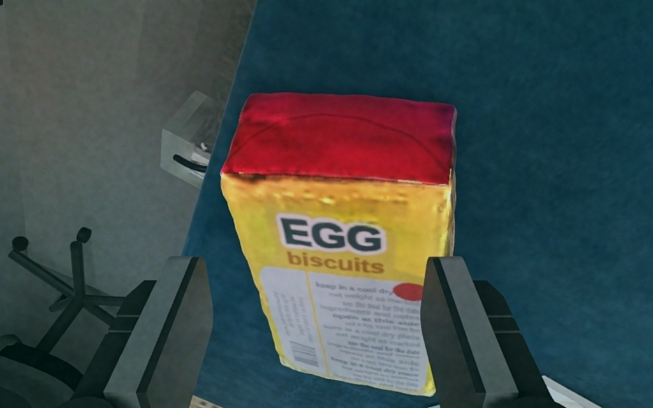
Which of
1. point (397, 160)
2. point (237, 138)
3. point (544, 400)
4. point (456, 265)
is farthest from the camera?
point (237, 138)

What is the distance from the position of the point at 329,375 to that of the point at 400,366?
0.171 ft

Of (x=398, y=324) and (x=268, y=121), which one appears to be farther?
(x=398, y=324)

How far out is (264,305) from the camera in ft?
0.87

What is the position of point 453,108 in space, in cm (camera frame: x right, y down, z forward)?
(5.7, -4.3, 21.5)

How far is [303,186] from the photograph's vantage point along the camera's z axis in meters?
0.19

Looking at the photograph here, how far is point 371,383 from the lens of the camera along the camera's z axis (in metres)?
0.29

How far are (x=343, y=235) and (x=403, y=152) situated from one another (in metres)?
0.04

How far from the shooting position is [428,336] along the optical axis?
0.11m

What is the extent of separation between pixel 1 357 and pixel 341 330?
164.8 centimetres

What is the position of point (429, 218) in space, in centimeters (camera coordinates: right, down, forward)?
(4.1, 0.6, 19.2)

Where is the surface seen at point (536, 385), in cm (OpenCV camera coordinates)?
(3.5, 3.0, 8.0)

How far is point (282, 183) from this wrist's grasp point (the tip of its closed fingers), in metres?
0.09

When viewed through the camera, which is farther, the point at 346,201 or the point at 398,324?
the point at 398,324

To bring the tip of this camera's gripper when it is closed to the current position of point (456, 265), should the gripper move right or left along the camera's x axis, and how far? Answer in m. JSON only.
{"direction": "right", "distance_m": 0.030}

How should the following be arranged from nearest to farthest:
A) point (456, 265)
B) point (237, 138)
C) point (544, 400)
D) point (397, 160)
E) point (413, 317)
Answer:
point (544, 400), point (456, 265), point (397, 160), point (237, 138), point (413, 317)

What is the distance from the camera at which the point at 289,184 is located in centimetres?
19.5

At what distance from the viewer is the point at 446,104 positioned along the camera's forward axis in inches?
8.48

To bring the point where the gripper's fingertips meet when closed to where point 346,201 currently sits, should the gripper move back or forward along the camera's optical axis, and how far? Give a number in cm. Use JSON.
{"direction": "forward", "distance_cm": 8.6}

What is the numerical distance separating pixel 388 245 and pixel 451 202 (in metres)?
0.03

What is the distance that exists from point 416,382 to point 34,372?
5.326 ft

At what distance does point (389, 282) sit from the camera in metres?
0.22

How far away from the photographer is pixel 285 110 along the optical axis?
0.22 m

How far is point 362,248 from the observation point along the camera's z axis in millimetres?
212

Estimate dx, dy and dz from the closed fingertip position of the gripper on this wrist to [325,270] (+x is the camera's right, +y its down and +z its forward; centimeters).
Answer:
(0.2, 1.0, 11.9)

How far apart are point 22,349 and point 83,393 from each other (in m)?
1.75
